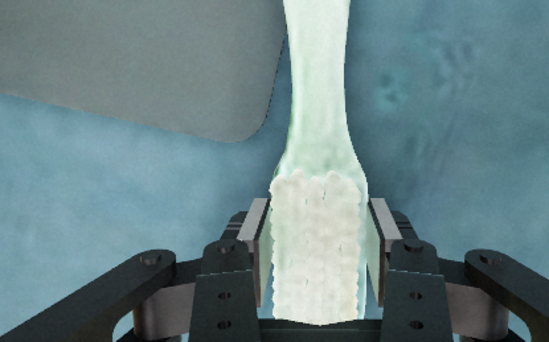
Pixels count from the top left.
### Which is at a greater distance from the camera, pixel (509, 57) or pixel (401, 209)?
pixel (401, 209)

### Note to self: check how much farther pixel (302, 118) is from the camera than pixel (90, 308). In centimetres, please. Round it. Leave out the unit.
5

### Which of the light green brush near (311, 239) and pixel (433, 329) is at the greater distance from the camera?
light green brush near (311, 239)

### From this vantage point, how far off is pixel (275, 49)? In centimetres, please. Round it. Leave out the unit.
15

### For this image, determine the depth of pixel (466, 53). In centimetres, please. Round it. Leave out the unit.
15

